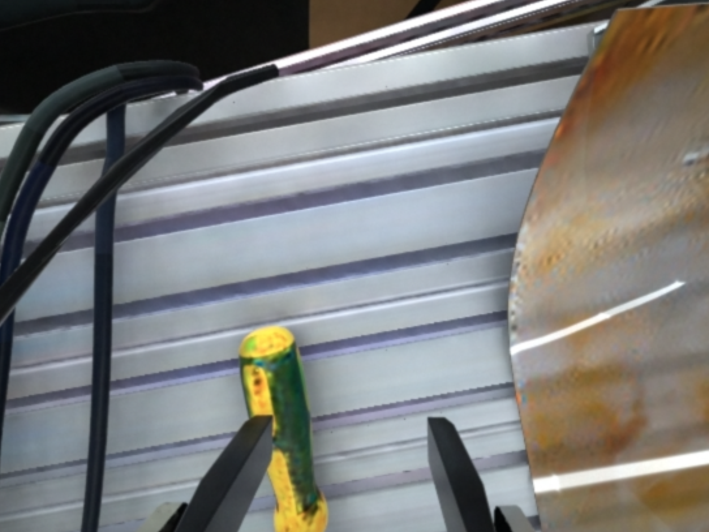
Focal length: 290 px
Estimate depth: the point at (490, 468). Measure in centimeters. 16.4
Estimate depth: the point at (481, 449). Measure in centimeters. 16.1
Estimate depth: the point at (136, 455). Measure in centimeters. 17.5
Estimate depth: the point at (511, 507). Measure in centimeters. 6.7
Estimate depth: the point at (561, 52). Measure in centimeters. 13.9
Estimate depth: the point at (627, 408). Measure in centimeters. 15.5
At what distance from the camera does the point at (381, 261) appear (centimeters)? 16.1
